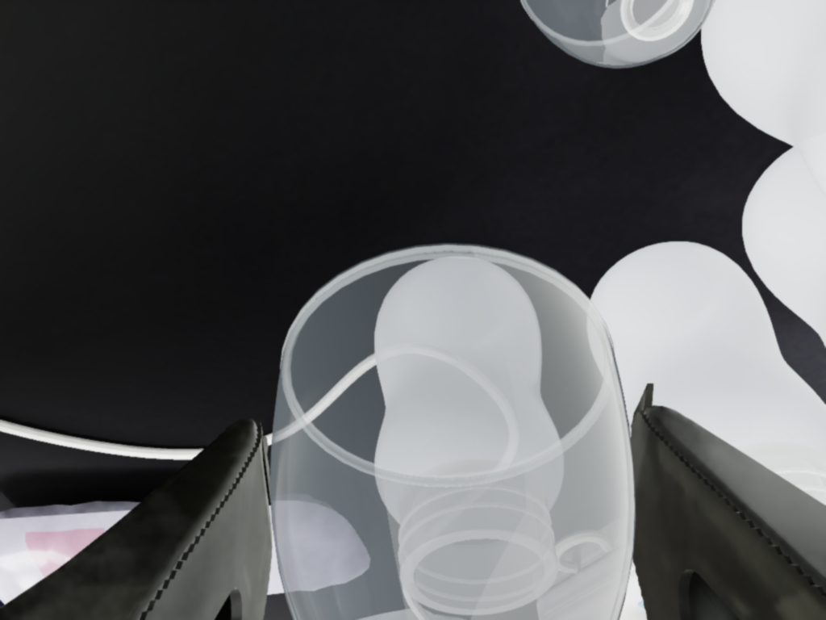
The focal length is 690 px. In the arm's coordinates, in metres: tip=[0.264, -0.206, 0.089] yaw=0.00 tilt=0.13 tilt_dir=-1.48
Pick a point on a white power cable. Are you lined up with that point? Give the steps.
White power cable: pixel (74, 444)
Going straight down, the gripper lands at: (424, 70)
Offset right in the image: about -0.138 m
Offset up in the image: about -0.147 m
Image right, in the arm's axes = (cos(yaw), sin(yaw)) = (cos(0.00), sin(0.00)) = (1.000, 0.000)
Image up, in the arm's axes = (-sin(yaw), cos(yaw)) = (0.000, 1.000)
Move = offset right * image right + offset up * image up = -0.138 * (1.000, 0.000) + (-0.147) * (0.000, 1.000) = (-0.138, -0.147) m
New position = tip + move = (0.264, -0.206) + (-0.138, -0.147) = (0.126, -0.353) m
Distance to move = sqrt((-0.138)^2 + (-0.147)^2) = 0.202 m
Lined up (within 0.02 m)? 0.202 >= 0.02, so no
